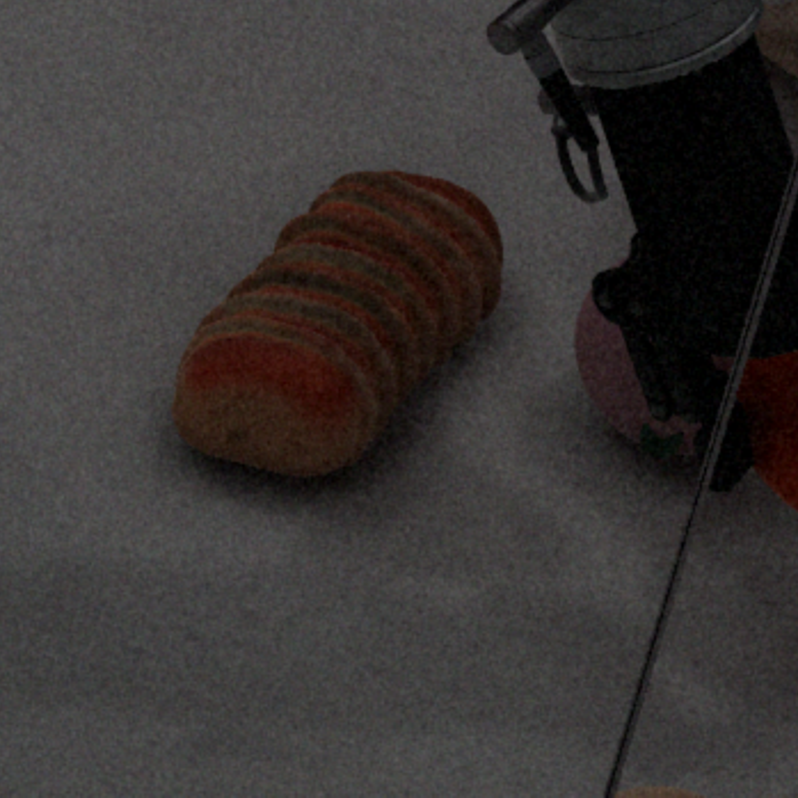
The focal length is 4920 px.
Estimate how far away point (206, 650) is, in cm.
140.5
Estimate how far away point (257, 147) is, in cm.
160.2
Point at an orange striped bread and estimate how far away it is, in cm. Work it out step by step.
Position in the image: (366, 254)
Opposite edges: (267, 258), (409, 390)
Size in pixels = √((409 - 267)² + (390 - 258)²) = 194 px
True size ≈ 6.2 cm
Distance from the camera = focal length × true size / size in pixels = 4920 × 6.2 / 194 = 157.2 cm
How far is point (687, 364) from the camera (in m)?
1.408
